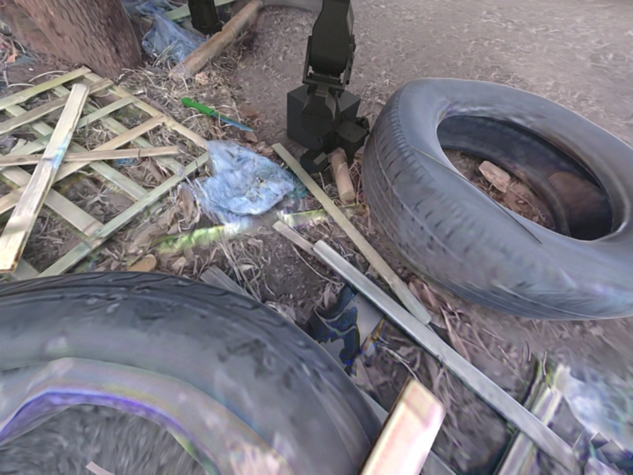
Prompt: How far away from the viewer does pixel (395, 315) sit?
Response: 0.364 m.

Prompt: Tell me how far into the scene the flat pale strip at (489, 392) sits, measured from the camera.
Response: 0.331 m.

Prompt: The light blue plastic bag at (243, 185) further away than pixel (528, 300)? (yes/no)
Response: Yes.

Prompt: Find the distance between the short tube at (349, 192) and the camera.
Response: 0.495 m.

